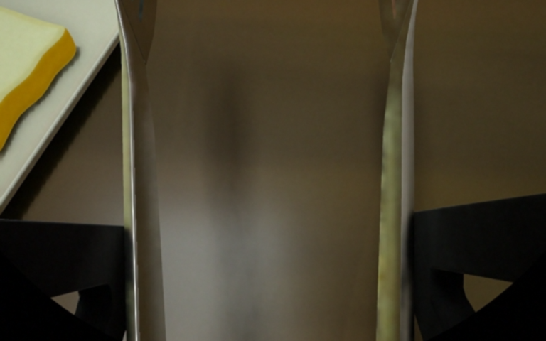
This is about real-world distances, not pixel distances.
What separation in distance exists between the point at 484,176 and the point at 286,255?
8.7cm

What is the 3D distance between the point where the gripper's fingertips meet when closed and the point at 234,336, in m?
0.079

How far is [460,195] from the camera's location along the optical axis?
18.5 cm

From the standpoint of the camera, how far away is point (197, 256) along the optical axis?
0.174 m

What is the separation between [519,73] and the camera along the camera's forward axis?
8.33 inches

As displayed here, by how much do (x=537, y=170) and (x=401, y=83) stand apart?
113mm

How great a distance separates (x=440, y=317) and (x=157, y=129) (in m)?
0.151

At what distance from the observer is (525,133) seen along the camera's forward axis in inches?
7.76

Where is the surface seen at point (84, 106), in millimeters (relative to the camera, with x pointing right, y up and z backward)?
(-83, 28, -205)

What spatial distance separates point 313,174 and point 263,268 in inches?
1.71

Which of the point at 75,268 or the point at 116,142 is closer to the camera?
the point at 75,268

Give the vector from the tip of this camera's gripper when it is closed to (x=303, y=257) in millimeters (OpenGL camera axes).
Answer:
(12, -16, -79)

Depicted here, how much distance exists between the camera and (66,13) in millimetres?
227

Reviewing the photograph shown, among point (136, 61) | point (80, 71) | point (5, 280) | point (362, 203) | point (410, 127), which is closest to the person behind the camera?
point (5, 280)

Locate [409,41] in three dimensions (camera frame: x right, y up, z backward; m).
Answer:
(0.028, 0.027, -0.098)

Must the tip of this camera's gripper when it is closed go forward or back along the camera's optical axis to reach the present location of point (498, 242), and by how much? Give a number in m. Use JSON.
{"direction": "back", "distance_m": 0.037}

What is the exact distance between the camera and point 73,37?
0.721 feet

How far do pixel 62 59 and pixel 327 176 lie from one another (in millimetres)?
128

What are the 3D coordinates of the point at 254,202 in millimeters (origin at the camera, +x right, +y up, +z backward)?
(-7, -12, -184)

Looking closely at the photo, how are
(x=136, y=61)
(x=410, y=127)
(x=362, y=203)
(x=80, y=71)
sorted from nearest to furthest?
(x=410, y=127), (x=136, y=61), (x=362, y=203), (x=80, y=71)

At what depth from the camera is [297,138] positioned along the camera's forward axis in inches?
7.75

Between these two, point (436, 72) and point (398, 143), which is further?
point (436, 72)

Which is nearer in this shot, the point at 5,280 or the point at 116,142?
the point at 5,280

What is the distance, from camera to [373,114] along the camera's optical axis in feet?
0.663

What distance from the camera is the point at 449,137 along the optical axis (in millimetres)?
197

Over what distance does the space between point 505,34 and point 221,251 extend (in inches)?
6.60

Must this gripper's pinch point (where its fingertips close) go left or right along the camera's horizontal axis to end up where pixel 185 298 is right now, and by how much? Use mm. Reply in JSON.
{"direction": "left", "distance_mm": 31}
